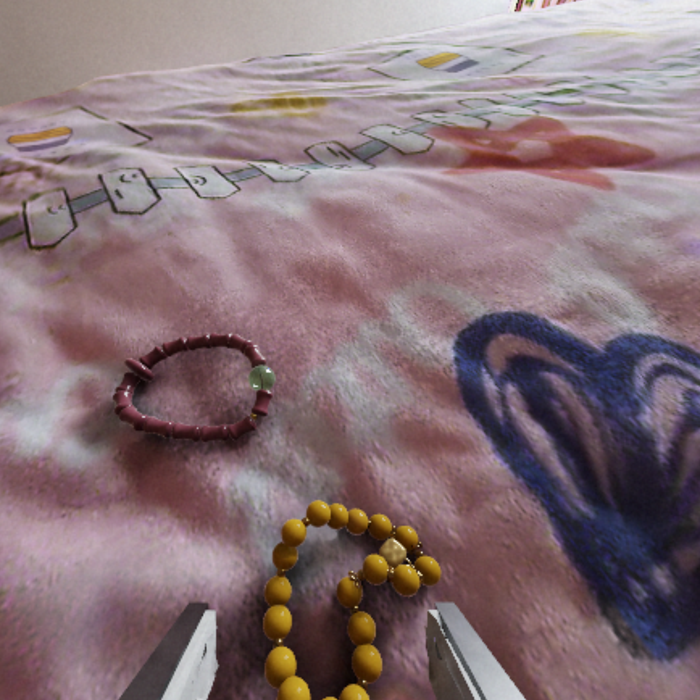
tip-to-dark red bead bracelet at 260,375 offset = 2.6 centimeters left; 6.3 centimeters up; 6.0 centimeters forward.
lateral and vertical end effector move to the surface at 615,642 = 8.6 centimeters right; 1.8 centimeters down.
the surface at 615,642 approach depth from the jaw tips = 2.2 centimeters.
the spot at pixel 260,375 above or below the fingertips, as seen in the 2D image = Above.
